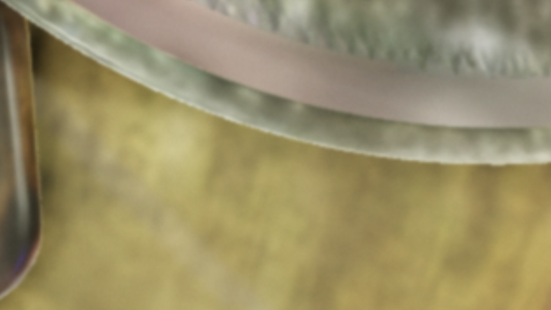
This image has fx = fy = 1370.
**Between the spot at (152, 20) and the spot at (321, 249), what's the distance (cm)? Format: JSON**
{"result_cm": 7.1}

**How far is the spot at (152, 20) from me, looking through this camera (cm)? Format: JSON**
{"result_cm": 24.1}

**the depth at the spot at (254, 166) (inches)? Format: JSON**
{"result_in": 11.2}

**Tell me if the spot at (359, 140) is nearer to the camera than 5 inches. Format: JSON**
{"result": false}

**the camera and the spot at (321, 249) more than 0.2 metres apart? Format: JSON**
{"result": true}

